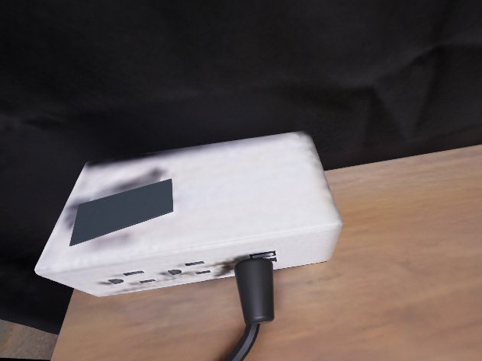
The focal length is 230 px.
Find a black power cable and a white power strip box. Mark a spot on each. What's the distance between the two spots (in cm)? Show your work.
Black power cable: at (246, 340), depth ≈ 10.2 cm
White power strip box: at (117, 233), depth ≈ 10.7 cm
Difference across the image ≈ 7.6 cm
Depth difference = 10.7 - 10.2 = 0.5 cm
Straight-line distance = sqrt(difference across the image^2 + depth difference^2) = sqrt(7.6^2 + 0.5^2) = 7.6 cm
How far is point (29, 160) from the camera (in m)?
0.141
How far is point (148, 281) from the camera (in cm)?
12.1
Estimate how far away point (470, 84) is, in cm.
13.8
